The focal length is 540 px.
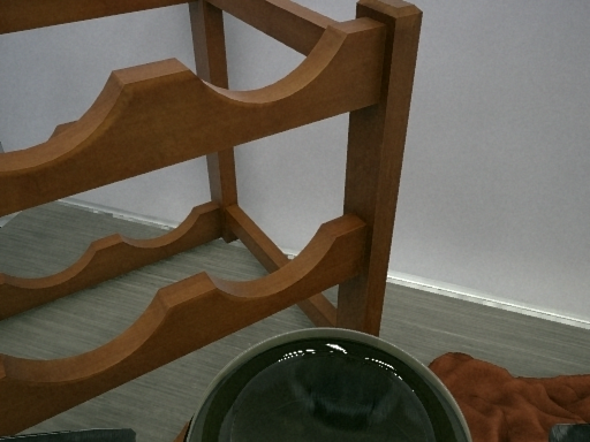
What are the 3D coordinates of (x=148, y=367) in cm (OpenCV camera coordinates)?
(-7.2, 7.2, 26.5)

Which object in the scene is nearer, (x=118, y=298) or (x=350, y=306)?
(x=350, y=306)

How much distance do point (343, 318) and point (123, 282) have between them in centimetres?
22.2

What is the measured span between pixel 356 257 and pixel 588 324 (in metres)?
0.278

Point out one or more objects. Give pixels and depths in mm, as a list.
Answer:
- brown wooden wine rack (370, 75): 246 mm

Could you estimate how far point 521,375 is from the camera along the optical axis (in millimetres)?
407

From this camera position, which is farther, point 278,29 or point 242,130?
point 278,29

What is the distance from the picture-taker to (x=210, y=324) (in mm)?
274

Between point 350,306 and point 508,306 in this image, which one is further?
point 508,306

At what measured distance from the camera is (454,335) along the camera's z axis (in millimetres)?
437

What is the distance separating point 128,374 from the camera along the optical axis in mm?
260

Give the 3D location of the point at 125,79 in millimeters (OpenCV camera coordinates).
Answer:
(-59, -49, 189)

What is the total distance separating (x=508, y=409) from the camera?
0.366 meters

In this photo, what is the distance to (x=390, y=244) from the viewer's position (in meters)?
0.315

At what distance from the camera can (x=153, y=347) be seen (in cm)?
26.0

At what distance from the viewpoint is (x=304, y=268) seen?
29.8cm

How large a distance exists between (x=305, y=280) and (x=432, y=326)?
19.0cm

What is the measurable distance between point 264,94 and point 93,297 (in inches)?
12.40
